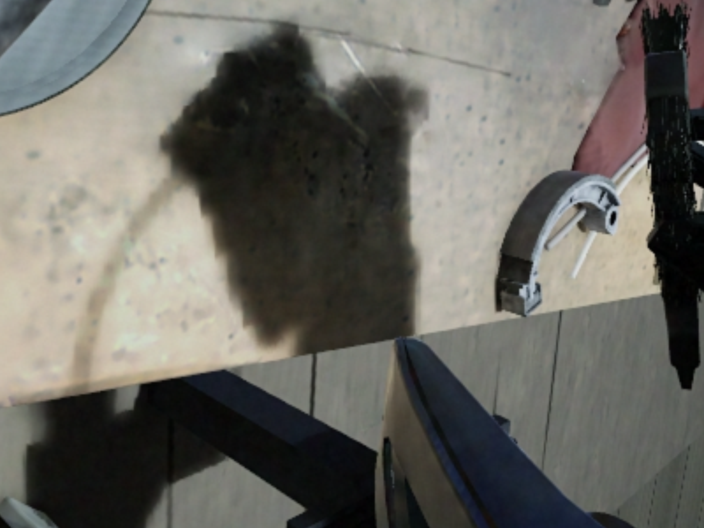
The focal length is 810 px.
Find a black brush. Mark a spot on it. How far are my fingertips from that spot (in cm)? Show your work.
Where the fingertips would meet: at (180, 379), depth ≈ 10.6 cm
Black brush: at (678, 183), depth ≈ 23.0 cm
Ahead = object depth - fingertip depth = 23.0 - 10.6 = 12.4 cm
Right of the fingertips ≈ 13.4 cm
Down from the fingertips ≈ -2.5 cm
Distance = √(ahead² + right² + down²) = √(12.4² + 13.4² + (-2.5)²) = 18.4 cm
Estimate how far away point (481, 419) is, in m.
0.085
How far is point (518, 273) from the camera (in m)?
0.525
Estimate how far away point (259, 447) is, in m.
0.607
